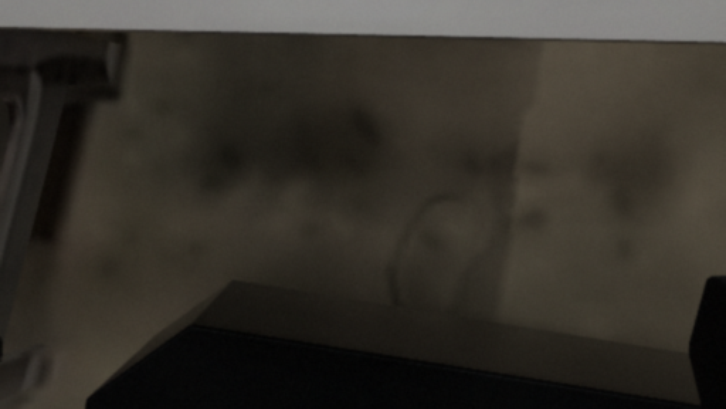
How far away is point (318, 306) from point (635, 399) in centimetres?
26.7

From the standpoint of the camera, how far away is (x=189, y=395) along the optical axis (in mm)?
577

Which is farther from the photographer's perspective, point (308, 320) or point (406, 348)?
point (308, 320)

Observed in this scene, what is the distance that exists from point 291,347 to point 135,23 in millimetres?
488

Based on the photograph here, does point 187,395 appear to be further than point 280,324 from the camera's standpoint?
No

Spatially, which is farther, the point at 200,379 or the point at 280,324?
the point at 280,324

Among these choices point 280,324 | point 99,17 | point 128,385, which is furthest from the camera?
point 280,324

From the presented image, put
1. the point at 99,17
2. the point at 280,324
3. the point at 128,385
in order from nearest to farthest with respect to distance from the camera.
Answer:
the point at 99,17, the point at 128,385, the point at 280,324

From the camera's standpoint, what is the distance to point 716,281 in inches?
4.52

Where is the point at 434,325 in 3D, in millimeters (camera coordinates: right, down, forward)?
(60, 102, 718)

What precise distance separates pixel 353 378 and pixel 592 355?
0.754ft

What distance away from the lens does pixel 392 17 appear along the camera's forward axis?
103mm

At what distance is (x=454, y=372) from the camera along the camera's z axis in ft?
1.899

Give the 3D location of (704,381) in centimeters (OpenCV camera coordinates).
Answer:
(4.7, 2.4, 11.9)

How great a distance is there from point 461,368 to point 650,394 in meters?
0.135

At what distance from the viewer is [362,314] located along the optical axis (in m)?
0.715

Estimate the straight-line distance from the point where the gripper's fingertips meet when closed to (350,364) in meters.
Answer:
0.465

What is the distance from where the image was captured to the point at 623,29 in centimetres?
10.4

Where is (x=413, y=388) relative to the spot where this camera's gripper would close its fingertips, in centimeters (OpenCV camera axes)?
(3.6, 10.9, 45.7)

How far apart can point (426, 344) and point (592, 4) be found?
54.8cm

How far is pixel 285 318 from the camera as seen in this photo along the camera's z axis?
2.116 ft

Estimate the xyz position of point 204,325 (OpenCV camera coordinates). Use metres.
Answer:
(-0.106, 0.082, 0.577)

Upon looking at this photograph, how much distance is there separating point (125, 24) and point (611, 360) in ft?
2.148

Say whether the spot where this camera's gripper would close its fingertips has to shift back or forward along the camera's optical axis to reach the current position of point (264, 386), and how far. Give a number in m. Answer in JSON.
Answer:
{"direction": "forward", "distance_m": 0.456}

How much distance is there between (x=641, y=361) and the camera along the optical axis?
71.3 centimetres

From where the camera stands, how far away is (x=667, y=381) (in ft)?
2.126

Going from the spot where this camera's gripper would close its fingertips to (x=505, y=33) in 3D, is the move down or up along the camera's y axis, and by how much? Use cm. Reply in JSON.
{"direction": "up", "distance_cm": 3.6}
